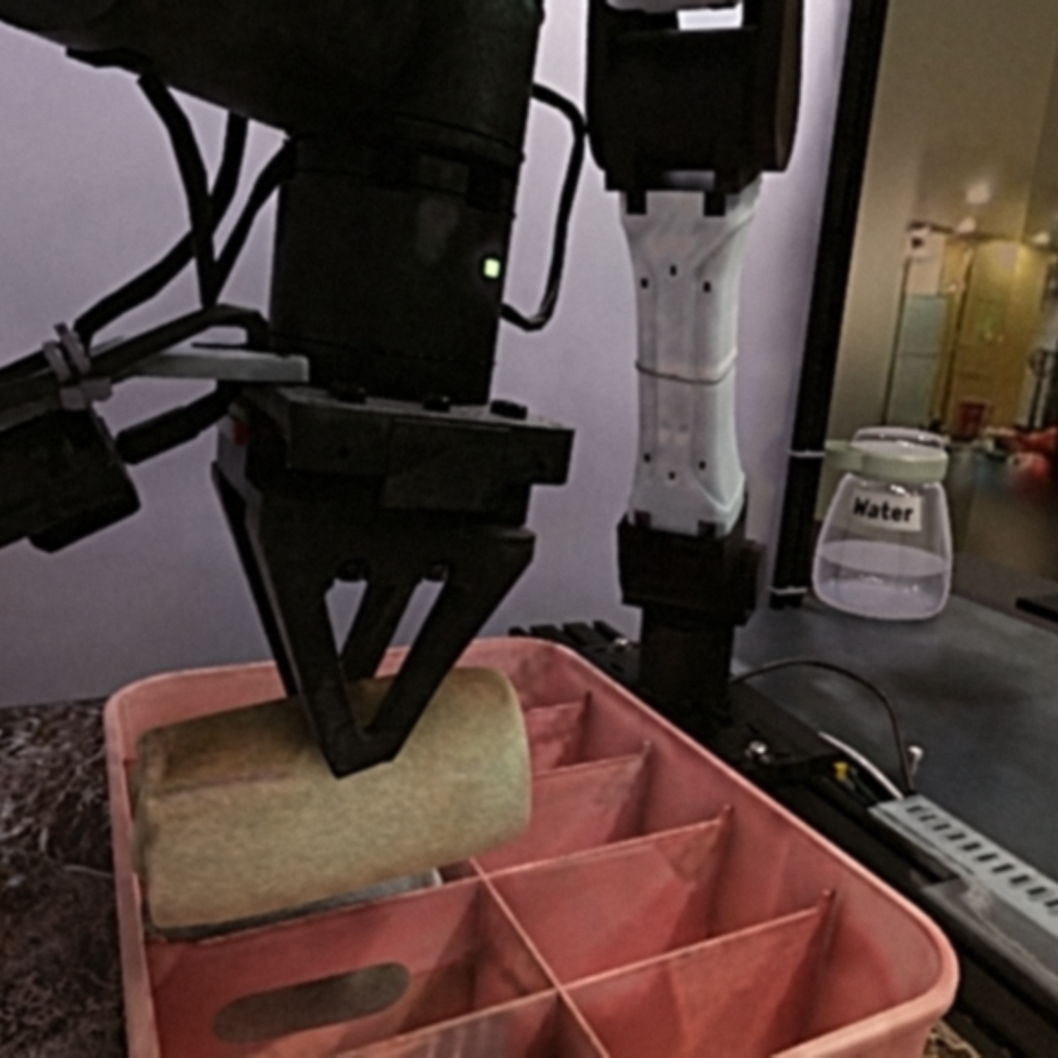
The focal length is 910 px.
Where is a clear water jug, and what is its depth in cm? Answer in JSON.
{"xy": [880, 553], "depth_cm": 83.7}
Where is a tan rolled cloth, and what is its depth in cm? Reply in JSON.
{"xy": [269, 814], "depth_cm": 22.7}
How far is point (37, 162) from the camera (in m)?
0.567
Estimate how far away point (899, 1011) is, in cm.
25.4
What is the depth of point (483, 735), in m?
0.255
